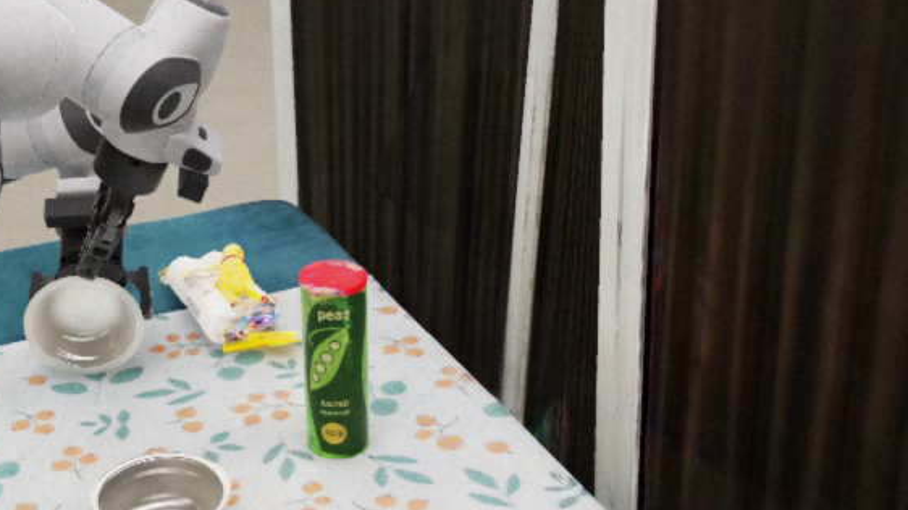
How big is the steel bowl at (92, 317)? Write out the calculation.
True size ≈ 13.3 cm
Edge pixels: (24, 325), (143, 325)
Apparent size = 143 - 24 = 119 px
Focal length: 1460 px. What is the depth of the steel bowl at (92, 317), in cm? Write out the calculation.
Depth = focal length × true size / apparent size = 1460 × 13.3 / 119 = 163.2 cm
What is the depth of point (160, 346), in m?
1.723
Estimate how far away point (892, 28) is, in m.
1.363
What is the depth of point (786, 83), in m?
1.423
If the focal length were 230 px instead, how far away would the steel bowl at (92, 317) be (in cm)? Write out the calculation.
Depth = focal length × true size / apparent size = 230 × 13.3 / 119 = 25.7 cm
